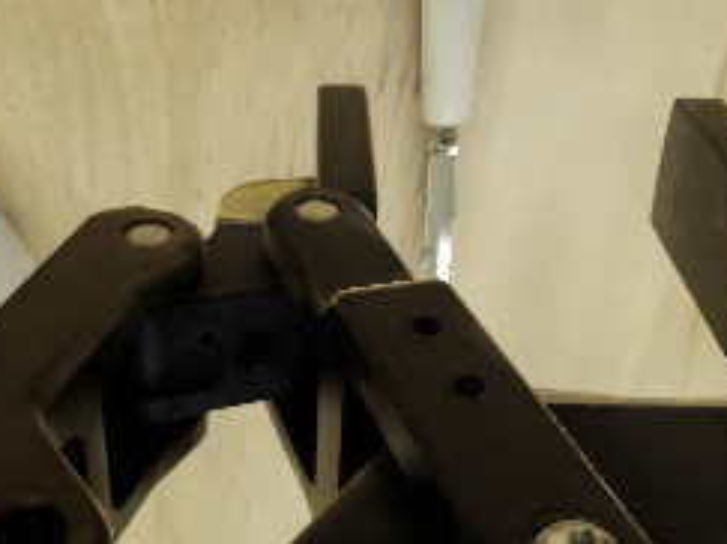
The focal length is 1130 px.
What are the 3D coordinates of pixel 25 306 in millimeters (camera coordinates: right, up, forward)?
(-32, -3, 105)

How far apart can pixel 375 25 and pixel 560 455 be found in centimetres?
13.4

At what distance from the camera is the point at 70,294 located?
0.352ft

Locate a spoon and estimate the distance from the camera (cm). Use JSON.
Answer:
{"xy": [450, 22], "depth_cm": 19.5}

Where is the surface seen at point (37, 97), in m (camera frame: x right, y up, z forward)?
(-0.062, 0.033, 0.209)

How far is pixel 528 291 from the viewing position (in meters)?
0.234

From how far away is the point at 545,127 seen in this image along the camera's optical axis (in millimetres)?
217

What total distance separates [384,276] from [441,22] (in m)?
0.093

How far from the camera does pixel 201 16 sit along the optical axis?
0.667 ft

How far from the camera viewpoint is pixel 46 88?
20.9cm

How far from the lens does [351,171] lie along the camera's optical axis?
13.8 centimetres

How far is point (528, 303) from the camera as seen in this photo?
23.6cm

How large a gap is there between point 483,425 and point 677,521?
0.017m

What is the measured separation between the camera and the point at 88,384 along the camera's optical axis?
0.102 m
